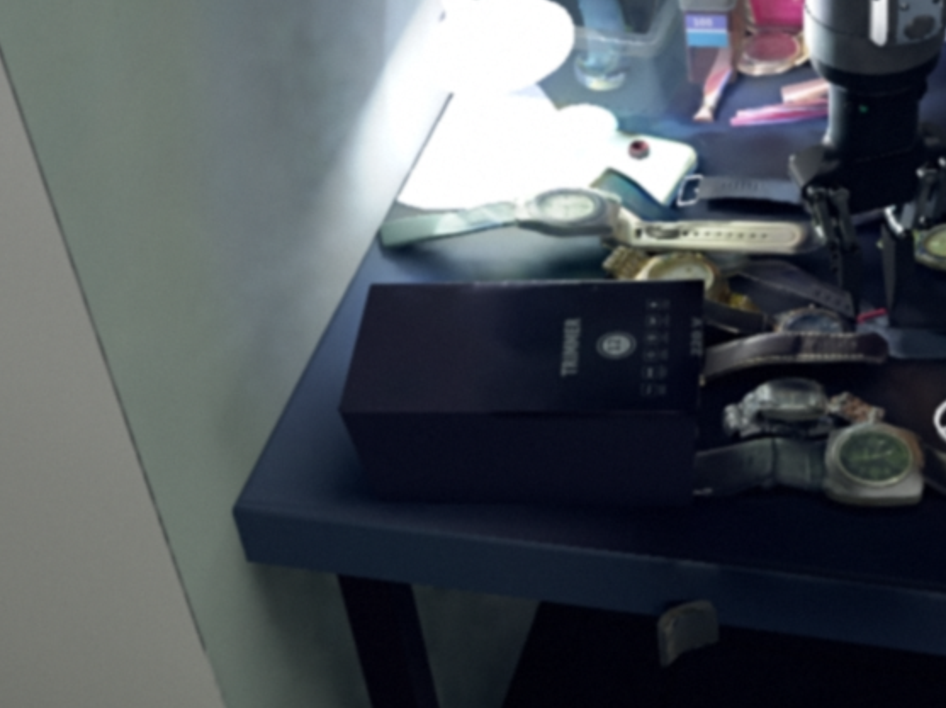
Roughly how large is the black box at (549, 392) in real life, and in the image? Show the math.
Actual size ≈ 19.5 cm
Opposite edges: (343, 392), (699, 392)
Apparent size = 699 - 343 = 356 px
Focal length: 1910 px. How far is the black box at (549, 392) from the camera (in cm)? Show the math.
Distance = focal length * actual size / apparent size = 1910 * 19.5 / 356 = 104.6 cm
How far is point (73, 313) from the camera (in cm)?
95.1
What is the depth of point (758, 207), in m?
1.26
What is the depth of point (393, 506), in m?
1.10
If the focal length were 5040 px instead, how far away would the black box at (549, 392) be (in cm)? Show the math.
Distance = focal length * actual size / apparent size = 5040 * 19.5 / 356 = 276.1 cm
